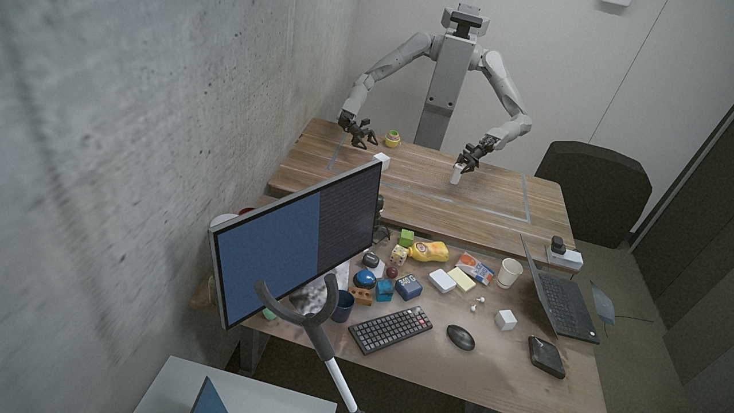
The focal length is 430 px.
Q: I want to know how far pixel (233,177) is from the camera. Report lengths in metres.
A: 1.61 m
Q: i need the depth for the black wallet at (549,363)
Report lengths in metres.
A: 1.52 m
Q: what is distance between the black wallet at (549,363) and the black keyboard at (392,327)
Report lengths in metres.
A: 0.56 m
